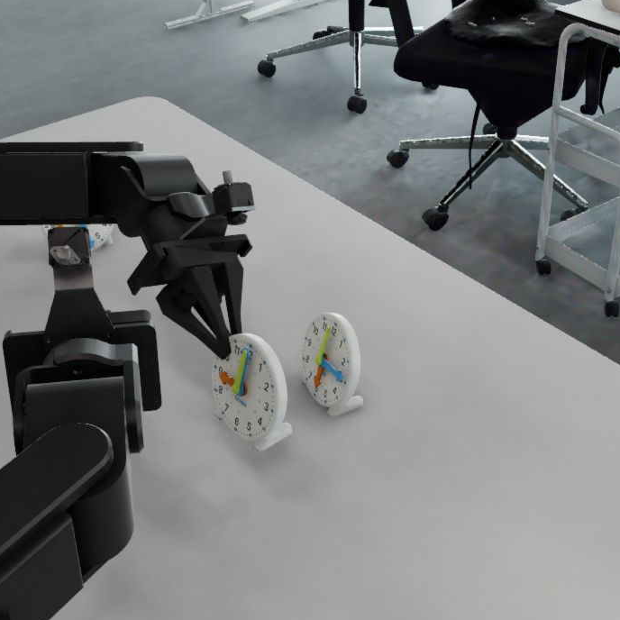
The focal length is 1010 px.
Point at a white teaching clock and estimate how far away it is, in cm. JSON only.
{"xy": [256, 394], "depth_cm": 85.2}
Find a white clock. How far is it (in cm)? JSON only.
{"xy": [319, 356], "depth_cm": 98.6}
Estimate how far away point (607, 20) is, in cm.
210.4
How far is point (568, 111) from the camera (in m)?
2.254
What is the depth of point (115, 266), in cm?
122.6
